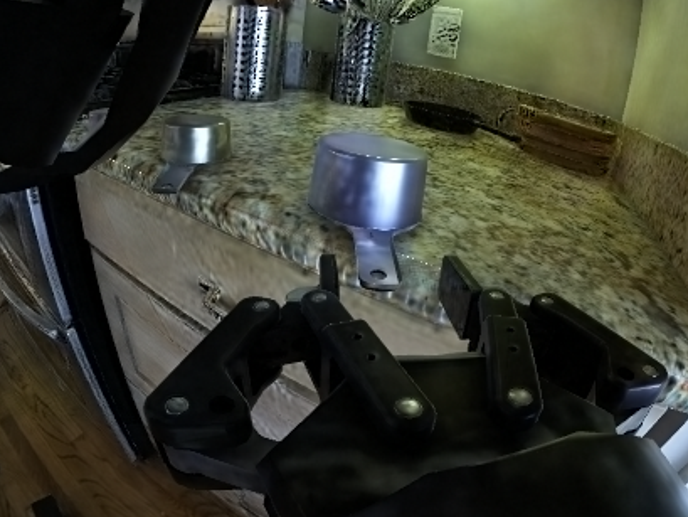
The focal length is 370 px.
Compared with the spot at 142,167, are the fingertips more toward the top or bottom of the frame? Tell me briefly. The fingertips are closer to the bottom edge than the spot at 142,167.
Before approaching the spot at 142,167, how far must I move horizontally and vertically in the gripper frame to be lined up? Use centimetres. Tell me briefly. Shift 19.8 centimetres left and 2.5 centimetres up.
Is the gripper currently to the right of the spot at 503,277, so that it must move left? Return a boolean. false
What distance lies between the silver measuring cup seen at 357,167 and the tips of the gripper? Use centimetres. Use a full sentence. The Euclidean distance from the gripper fingertips to the silver measuring cup seen at 357,167 is 8.1 centimetres.
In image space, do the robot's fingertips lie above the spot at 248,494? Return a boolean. True.
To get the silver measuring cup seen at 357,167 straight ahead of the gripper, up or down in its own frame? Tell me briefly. It's up.
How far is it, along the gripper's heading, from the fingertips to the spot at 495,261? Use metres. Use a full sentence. The fingertips would draw level with the spot at 495,261 after a forward move of 0.051 metres.
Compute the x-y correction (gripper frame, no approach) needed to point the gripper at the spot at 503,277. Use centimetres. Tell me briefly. The gripper should go 8.0 centimetres right and 2.2 centimetres down.
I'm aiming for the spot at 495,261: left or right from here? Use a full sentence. With respect to the fingers, the spot at 495,261 is located on the right.
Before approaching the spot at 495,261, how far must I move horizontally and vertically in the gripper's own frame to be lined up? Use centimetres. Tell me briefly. Go 8.2 centimetres right and 1.9 centimetres down.
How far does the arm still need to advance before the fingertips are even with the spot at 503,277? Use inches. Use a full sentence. To be level with the spot at 503,277, the gripper must still advance 1.3 inches.
